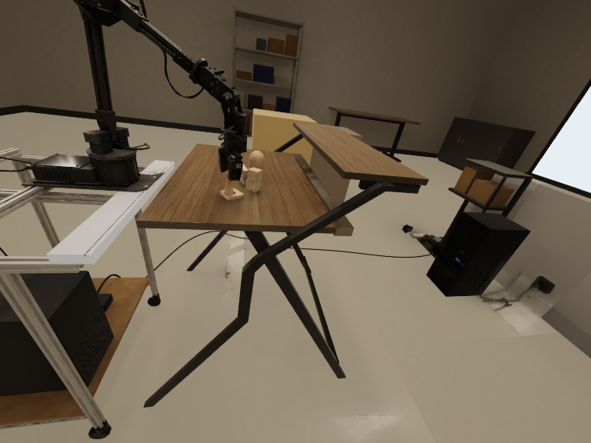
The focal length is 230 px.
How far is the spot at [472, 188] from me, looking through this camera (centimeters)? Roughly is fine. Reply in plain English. The camera depth at the spot at [472, 188] is 161 centimetres.
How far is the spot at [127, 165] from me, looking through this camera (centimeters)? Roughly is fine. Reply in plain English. The camera depth at the spot at [127, 165] is 57 centimetres.
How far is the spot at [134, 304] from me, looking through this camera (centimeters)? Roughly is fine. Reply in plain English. The camera depth at the spot at [134, 304] is 90 centimetres.
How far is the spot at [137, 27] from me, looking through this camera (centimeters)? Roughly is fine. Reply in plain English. The camera depth at the spot at [137, 27] is 43 centimetres.
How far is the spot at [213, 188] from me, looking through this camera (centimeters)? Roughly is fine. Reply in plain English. The camera depth at the spot at [213, 188] is 63 centimetres.
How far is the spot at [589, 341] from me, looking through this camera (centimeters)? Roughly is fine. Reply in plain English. The camera depth at the spot at [589, 341] is 123 centimetres.
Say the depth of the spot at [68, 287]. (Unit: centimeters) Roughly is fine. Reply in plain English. The spot at [68, 287] has a depth from the camera of 58 centimetres.
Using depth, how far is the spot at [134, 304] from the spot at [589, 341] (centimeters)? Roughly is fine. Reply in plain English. In the real scene, the spot at [134, 304] and the spot at [589, 341] are separated by 219 centimetres, point to point.
